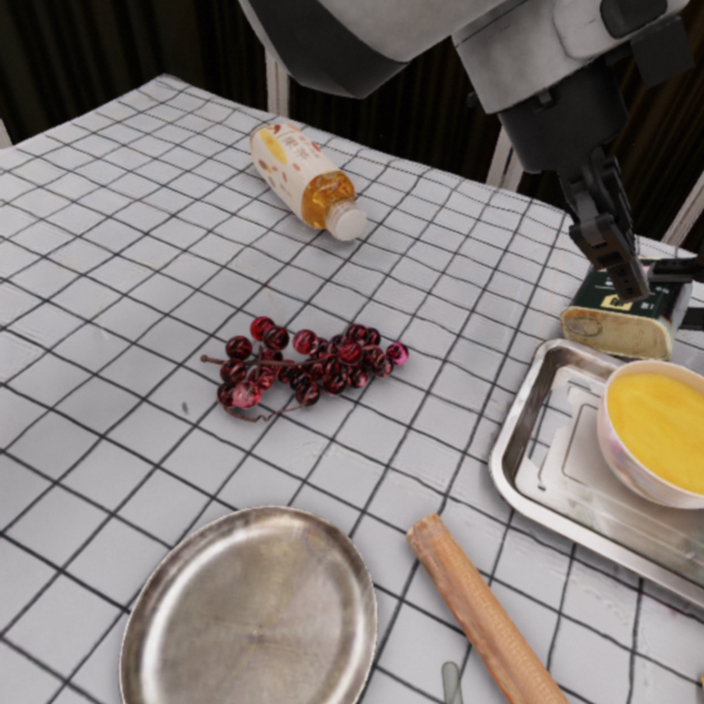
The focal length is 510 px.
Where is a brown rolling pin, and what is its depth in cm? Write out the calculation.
Position in the image: (528, 694)
Endpoints: (473, 646), (512, 619)
Apparent size = sqrt((512 - 473)**2 + (646 - 619)**2) = 47 px
True size ~ 2.7 cm
Depth = focal length * true size / apparent size = 510 * 2.7 / 47 = 29.3 cm
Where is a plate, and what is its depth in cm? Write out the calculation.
Position in the image: (265, 639)
Endpoints: (129, 617), (378, 617)
Apparent size = 378 - 129 = 249 px
True size ~ 13.9 cm
Depth = focal length * true size / apparent size = 510 * 13.9 / 249 = 28.5 cm
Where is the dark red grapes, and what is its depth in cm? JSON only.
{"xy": [361, 352], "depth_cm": 40.5}
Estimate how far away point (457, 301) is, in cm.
51.0
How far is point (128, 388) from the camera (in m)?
0.391
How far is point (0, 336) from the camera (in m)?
0.408
